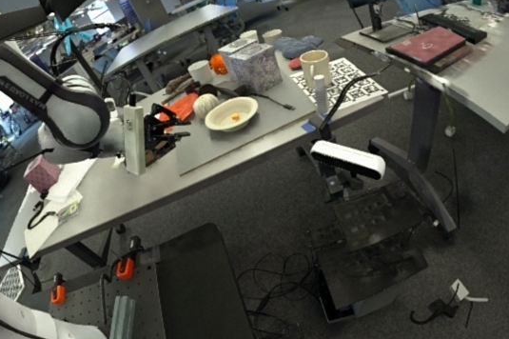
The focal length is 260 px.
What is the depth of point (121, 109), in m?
0.679
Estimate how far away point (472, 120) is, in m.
1.133
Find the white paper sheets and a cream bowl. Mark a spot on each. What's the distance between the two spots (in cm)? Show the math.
White paper sheets: at (62, 187), depth ≈ 91.0 cm
Cream bowl: at (219, 115), depth ≈ 76.6 cm
Gap across the image ≈ 68.7 cm
Depth gap = 91.0 − 76.6 = 14.4 cm
Distance = √(gap across the image² + depth gap²) = √(68.7² + 14.4²) = 70.2 cm
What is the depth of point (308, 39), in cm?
95.0
